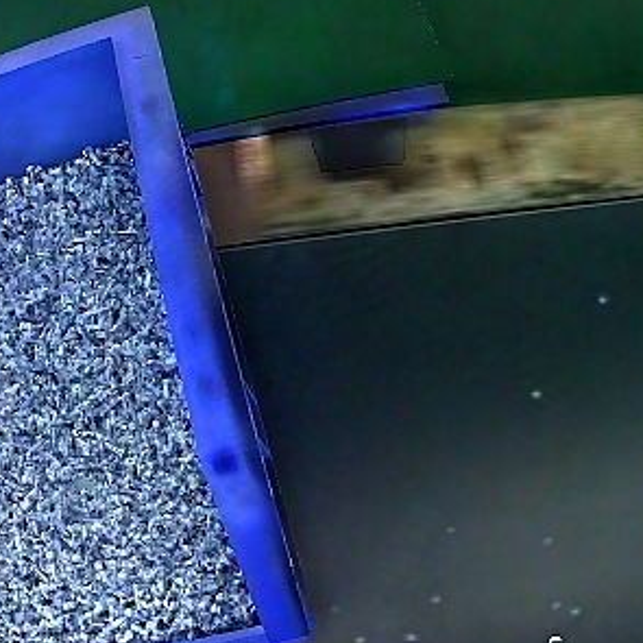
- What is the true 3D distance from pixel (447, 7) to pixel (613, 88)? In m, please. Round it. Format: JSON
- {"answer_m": 0.08}
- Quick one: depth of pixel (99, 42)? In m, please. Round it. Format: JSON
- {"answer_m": 0.16}
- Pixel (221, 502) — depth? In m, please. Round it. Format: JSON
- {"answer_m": 0.13}
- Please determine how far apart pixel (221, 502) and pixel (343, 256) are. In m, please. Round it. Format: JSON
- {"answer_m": 0.11}
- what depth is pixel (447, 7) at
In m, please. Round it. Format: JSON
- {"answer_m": 0.27}
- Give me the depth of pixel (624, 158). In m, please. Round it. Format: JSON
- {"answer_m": 0.23}
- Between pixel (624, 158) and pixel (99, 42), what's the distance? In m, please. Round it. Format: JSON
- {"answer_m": 0.19}
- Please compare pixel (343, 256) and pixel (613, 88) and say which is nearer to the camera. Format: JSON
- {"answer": "pixel (343, 256)"}
